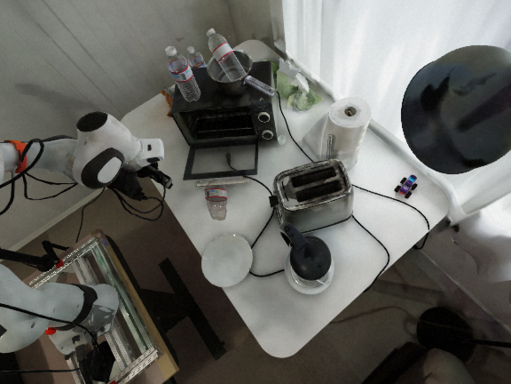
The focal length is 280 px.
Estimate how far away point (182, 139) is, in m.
1.168
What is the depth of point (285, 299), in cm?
87.0
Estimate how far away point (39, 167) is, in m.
0.646
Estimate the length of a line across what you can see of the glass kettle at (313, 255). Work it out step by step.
Actual size ~ 13.4 cm
Edge pixels: (284, 260), (331, 253)
Size in the image = sqrt((331 - 284)**2 + (260 - 253)**2) = 48 px
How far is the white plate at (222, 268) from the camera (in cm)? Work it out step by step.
Actual size ~ 16.9 cm
Edge pixels: (226, 235), (226, 287)
Size in the image = 287 - 235 = 52 px
Depth = focal length * actual size / size in the image = 280 * 16.9 / 52 = 91.0 cm
